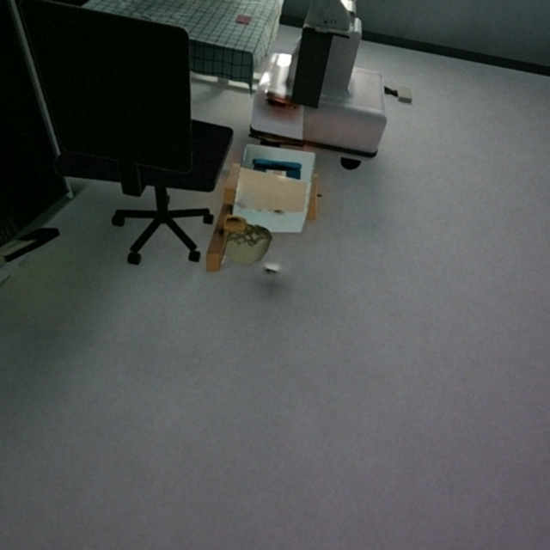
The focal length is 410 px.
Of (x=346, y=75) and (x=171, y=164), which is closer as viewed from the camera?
(x=171, y=164)

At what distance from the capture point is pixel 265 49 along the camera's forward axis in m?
1.730

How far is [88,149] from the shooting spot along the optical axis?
1.278 meters

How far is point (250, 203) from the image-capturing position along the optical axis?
1.848 m

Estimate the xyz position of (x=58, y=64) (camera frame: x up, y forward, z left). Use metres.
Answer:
(0.558, 1.088, 0.572)

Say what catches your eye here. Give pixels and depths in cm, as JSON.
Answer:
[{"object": "office chair", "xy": [131, 116], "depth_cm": 117.3}, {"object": "white tub", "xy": [285, 198], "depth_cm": 183.3}]

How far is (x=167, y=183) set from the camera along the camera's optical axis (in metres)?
1.435

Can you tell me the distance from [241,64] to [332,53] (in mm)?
702

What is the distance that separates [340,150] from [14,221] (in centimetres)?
162.7

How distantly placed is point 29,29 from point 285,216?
3.862 ft

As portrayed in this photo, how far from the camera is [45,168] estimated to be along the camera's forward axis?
5.775 ft

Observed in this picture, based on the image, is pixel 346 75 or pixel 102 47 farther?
pixel 346 75

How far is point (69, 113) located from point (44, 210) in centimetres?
80.2

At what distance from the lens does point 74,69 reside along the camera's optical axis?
43.01 inches

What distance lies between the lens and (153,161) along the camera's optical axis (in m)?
1.279

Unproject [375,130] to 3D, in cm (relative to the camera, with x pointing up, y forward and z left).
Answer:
(76.4, 216.9, -53.3)

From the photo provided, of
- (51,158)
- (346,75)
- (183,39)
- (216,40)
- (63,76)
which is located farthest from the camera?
(346,75)

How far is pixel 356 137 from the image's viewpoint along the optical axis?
2216mm
